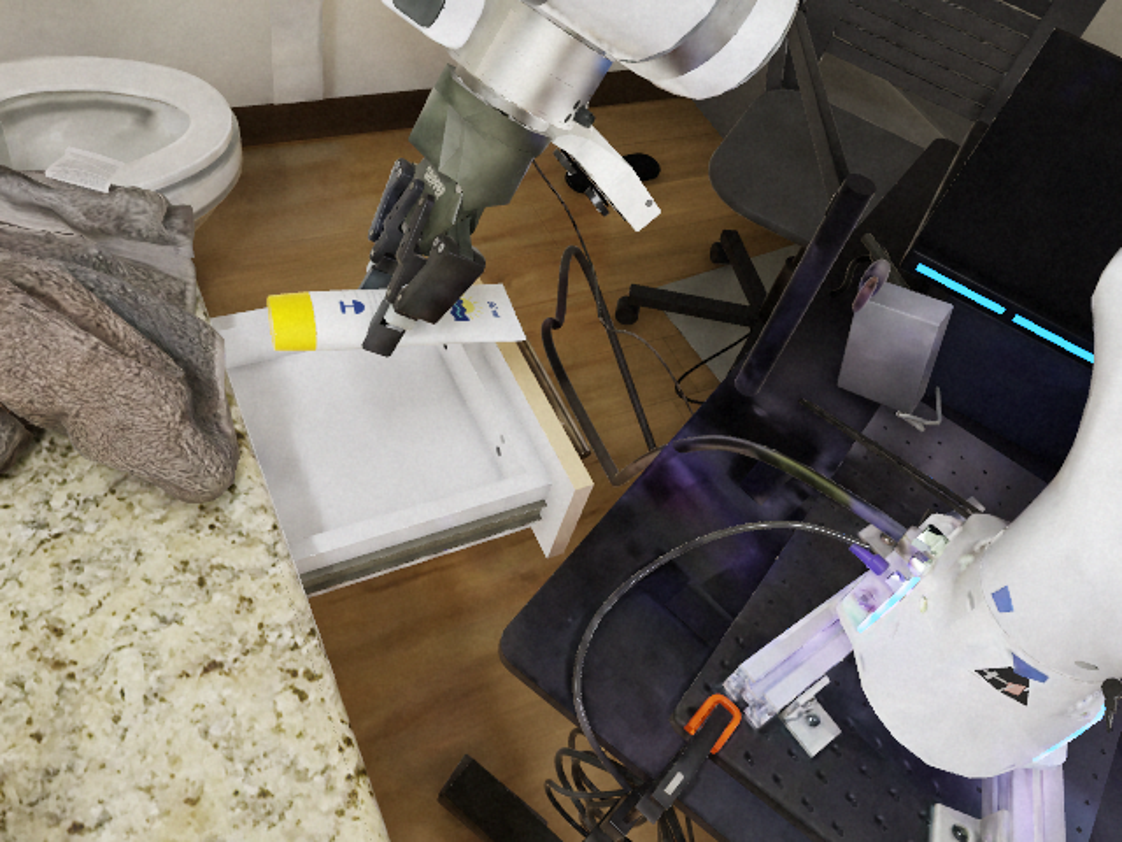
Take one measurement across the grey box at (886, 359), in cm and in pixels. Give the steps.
Actual size ≈ 11.8 cm
Opposite edges: (873, 401), (910, 291)
Size in pixels = sqrt((910 - 873)^2 + (401 - 291)^2) = 116 px
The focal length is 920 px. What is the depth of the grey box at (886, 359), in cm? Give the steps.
Distance from the camera = focal length * actual size / size in pixels = 920 * 11.8 / 116 = 93.6 cm
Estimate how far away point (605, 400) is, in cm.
181.7
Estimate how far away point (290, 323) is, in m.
0.568
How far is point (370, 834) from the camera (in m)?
0.501
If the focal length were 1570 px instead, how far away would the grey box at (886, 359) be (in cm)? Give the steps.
Distance from the camera = focal length * actual size / size in pixels = 1570 * 11.8 / 116 = 159.7 cm
